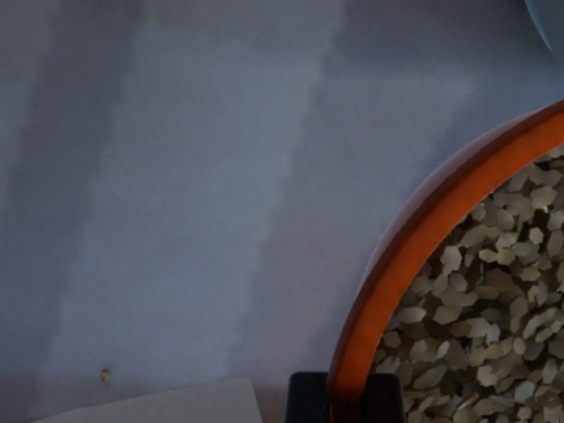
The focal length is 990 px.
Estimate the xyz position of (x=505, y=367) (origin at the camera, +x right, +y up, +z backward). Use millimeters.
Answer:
(44, -31, -193)

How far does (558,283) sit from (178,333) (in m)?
0.149

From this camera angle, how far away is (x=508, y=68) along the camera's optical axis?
29.9 cm

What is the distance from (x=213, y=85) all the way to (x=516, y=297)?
12.6cm

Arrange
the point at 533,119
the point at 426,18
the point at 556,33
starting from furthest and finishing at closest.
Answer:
the point at 426,18, the point at 556,33, the point at 533,119

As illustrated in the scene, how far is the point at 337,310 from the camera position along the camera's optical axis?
317 millimetres

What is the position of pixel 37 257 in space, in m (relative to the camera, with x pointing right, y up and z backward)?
(-0.069, -0.013, -0.287)

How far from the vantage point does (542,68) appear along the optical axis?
30.2cm

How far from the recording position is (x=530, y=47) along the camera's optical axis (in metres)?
0.298

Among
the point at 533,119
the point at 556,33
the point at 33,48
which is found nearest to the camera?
the point at 533,119

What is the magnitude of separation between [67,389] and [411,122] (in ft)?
0.433

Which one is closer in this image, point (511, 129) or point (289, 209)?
point (511, 129)

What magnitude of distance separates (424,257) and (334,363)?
0.023 m

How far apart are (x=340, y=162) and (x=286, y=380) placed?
76mm

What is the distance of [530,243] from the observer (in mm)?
184

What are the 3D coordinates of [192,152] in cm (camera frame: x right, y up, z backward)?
(-2.5, 1.7, -28.6)

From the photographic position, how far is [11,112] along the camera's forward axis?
270 mm

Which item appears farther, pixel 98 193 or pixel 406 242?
pixel 98 193

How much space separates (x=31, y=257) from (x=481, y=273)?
0.150 m

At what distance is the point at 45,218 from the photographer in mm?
283

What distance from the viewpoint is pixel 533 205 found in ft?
0.586

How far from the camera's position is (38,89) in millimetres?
269
